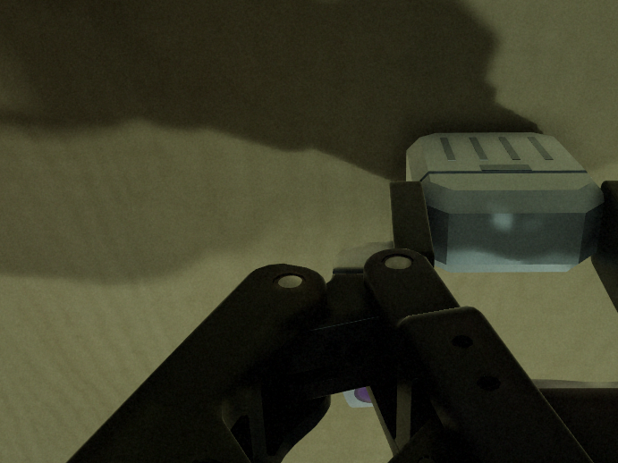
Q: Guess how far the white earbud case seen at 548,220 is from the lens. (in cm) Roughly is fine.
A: It's roughly 16 cm from the lens.
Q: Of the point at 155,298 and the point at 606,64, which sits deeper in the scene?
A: The point at 155,298 lies farther out.
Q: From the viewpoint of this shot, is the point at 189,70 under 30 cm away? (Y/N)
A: Y
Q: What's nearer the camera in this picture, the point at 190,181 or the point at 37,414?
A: The point at 190,181 is closest.
